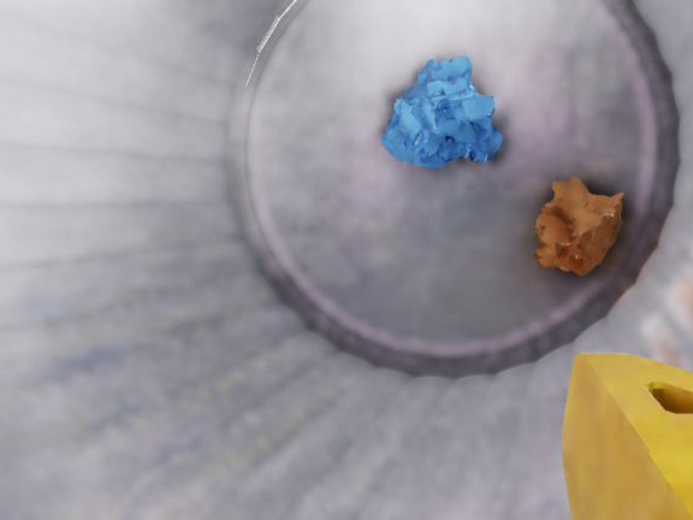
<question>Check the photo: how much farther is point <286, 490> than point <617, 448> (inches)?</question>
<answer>7.3</answer>
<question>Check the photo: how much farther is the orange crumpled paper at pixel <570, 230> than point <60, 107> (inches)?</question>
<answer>2.2</answer>
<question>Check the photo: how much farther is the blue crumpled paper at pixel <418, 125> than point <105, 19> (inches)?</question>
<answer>2.1</answer>
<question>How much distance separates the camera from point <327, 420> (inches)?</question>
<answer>12.7</answer>
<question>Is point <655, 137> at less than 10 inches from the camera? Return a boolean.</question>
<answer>False</answer>
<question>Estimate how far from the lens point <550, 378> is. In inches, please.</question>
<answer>13.1</answer>
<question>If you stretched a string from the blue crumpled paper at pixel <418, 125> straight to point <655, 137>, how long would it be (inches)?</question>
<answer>3.8</answer>
